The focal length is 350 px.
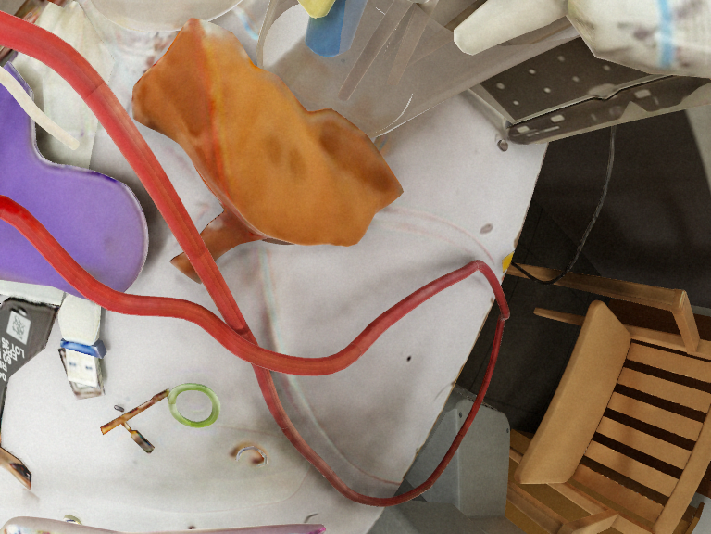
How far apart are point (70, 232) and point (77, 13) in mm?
80

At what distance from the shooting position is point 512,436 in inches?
47.67

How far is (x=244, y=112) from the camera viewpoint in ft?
0.27

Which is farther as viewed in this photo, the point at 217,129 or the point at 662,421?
the point at 662,421

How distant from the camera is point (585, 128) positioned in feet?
0.39

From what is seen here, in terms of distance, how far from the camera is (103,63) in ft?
0.26

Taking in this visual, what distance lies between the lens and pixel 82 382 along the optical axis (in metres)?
0.09

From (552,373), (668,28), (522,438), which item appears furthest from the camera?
(552,373)

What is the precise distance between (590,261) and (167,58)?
1.69 meters

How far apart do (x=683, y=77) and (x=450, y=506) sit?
596 mm

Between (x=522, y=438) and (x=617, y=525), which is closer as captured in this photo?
(x=617, y=525)

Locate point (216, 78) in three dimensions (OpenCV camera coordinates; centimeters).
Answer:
(-3.7, -5.0, 7.9)

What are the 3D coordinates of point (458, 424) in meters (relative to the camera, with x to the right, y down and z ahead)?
(0.196, 0.298, 0.602)

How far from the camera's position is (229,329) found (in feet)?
0.24

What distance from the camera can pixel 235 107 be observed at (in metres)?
0.08

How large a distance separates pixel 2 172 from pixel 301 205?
0.10 metres

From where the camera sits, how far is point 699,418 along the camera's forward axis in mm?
835
